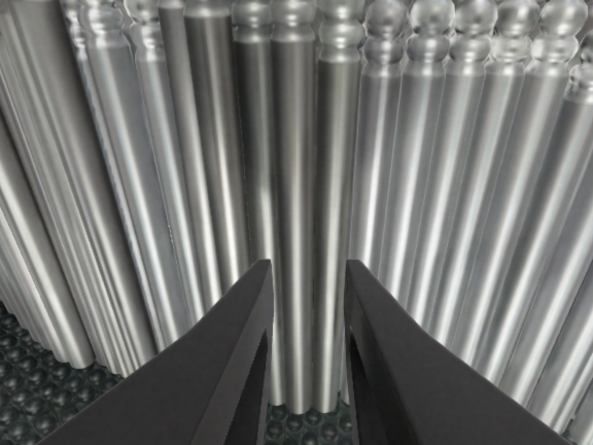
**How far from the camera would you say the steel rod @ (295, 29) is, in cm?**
Its depth is about 8.0 cm.

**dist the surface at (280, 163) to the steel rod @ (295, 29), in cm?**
Around 2.9 cm, point to point.

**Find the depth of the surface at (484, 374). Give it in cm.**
I'd say 14.1 cm.

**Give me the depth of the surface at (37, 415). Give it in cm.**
Somewhere near 20.2 cm.

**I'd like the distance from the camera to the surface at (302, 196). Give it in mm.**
Around 100 mm.

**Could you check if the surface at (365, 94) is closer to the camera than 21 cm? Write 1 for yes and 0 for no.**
1

